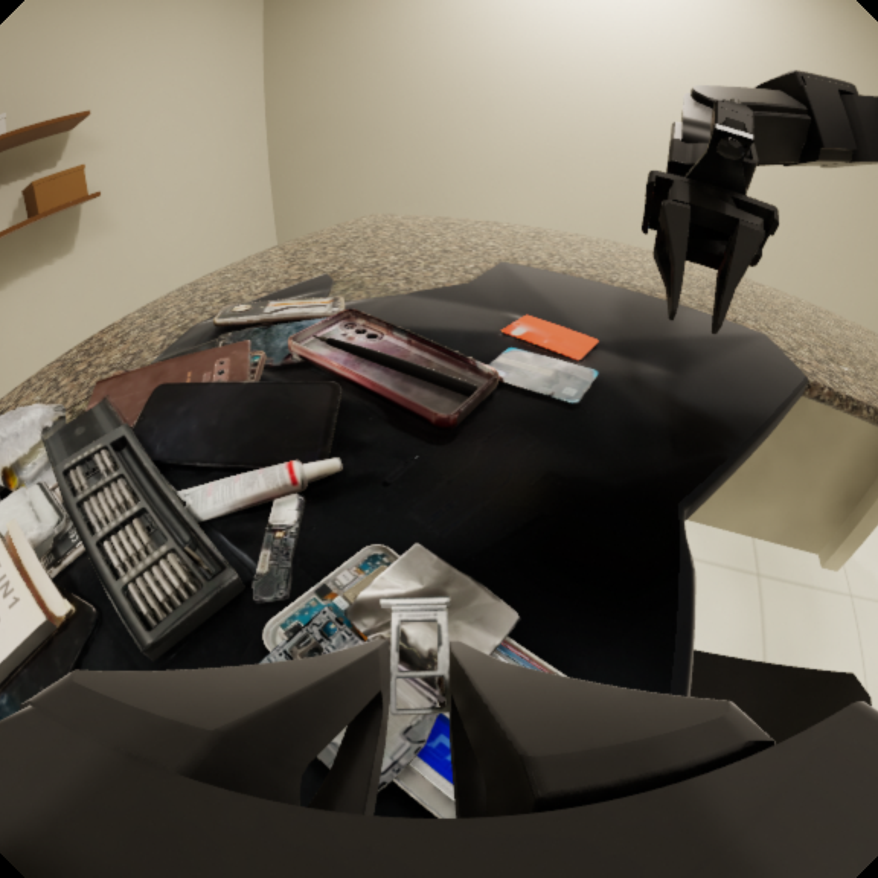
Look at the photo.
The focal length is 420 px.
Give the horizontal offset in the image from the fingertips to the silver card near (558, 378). 10.0 cm to the right
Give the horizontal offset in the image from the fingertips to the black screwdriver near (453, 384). 1.5 cm to the right
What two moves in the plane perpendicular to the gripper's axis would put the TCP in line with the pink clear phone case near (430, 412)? 0.2 cm to the left, then 7.2 cm up
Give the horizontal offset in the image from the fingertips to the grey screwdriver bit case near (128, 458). 20.2 cm to the left
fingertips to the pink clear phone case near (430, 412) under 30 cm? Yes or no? Yes
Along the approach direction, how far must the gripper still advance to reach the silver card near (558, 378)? ~23.4 cm
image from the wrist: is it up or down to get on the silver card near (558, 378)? Up
